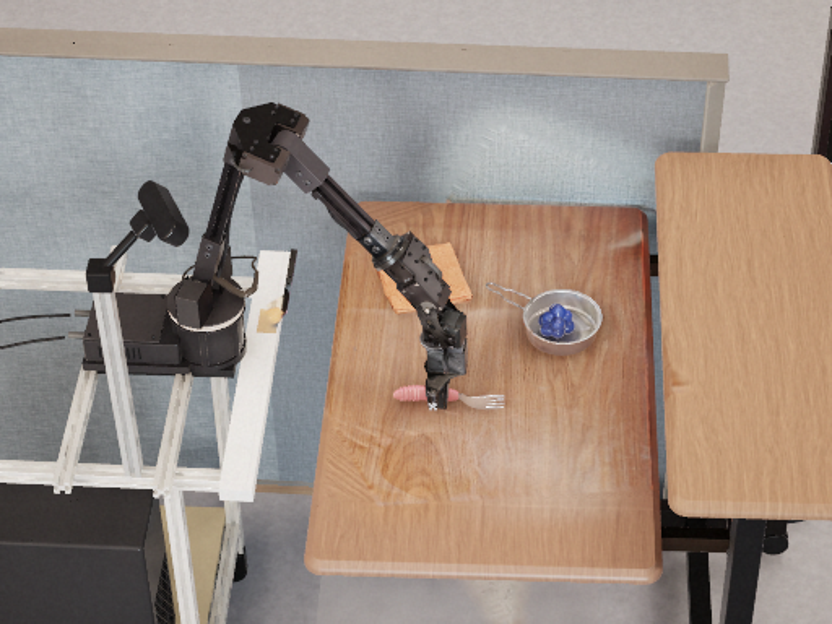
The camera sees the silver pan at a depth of 2.73 m.
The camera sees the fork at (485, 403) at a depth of 2.60 m.
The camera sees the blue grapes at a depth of 2.68 m.
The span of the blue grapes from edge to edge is 0.04 m.
